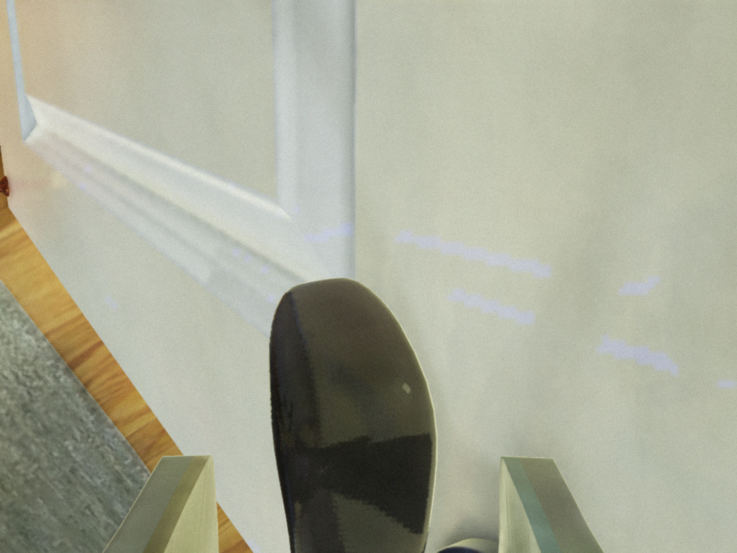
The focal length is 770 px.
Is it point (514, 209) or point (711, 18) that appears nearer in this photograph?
point (711, 18)

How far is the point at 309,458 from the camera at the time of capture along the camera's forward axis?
0.101m

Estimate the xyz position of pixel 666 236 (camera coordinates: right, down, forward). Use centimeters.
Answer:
(4.5, -0.6, 11.8)

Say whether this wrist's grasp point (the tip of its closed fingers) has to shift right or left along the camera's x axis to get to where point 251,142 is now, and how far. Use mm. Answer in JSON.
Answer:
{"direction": "left", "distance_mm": 36}

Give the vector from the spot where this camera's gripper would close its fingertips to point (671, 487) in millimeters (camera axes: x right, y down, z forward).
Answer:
(50, -2, 7)

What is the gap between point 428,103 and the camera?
0.165 m

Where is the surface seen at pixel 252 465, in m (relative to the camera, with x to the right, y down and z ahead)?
(-0.044, 0.072, 0.295)

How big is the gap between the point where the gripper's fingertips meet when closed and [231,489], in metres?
0.219

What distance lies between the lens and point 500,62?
144 millimetres

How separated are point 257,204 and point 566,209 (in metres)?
0.147

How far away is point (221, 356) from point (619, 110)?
0.218 metres

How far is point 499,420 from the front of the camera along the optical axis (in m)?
0.159

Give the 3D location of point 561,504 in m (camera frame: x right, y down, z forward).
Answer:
(0.024, 0.029, 0.097)

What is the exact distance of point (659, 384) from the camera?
0.123 meters

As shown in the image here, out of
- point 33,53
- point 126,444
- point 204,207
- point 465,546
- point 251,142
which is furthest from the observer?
point 126,444

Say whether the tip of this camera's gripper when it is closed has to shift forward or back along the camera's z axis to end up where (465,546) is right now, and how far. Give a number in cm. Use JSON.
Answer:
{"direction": "forward", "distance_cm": 5.1}

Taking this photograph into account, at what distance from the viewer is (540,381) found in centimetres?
14.7

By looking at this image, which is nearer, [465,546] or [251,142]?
[465,546]

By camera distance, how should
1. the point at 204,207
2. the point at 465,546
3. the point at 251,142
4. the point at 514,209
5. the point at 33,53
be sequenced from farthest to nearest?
the point at 33,53 > the point at 204,207 > the point at 251,142 > the point at 465,546 > the point at 514,209

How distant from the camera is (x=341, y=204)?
0.224 m

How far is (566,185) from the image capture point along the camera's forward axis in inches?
5.27

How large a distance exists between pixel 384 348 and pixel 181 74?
225 mm

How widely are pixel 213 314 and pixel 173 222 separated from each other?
7.7cm

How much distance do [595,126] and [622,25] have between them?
0.016m

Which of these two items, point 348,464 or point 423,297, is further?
point 423,297

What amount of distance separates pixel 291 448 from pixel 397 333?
2.3cm

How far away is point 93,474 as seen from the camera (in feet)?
3.508
